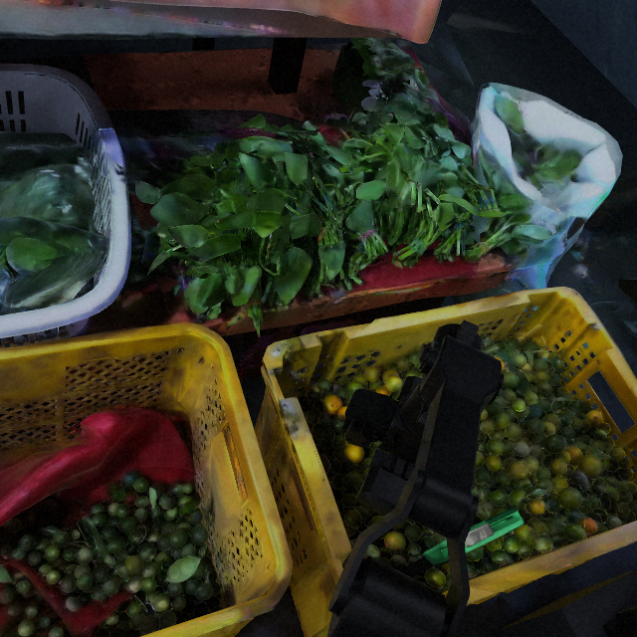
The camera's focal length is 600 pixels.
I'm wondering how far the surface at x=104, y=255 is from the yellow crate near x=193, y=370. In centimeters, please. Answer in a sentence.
The estimated distance from the surface at x=104, y=255 to the yellow crate near x=193, y=370 is 21.7 centimeters.

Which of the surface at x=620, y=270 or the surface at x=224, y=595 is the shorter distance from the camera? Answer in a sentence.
Weighing the surface at x=620, y=270 against the surface at x=224, y=595 for camera distance, the nearer is the surface at x=224, y=595.

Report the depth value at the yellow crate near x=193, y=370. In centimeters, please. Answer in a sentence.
Measured from the camera, the yellow crate near x=193, y=370 is 83.4 centimeters away.

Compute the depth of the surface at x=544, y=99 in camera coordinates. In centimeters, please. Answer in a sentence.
The distance from the camera to the surface at x=544, y=99 is 108.7 centimeters.

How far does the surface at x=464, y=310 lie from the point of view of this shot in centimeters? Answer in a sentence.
The camera is separated from the surface at x=464, y=310 by 89.4 centimeters.

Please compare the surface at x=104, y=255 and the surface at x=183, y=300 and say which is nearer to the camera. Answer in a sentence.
Measured from the camera, the closer of the surface at x=104, y=255 and the surface at x=183, y=300 is the surface at x=104, y=255.

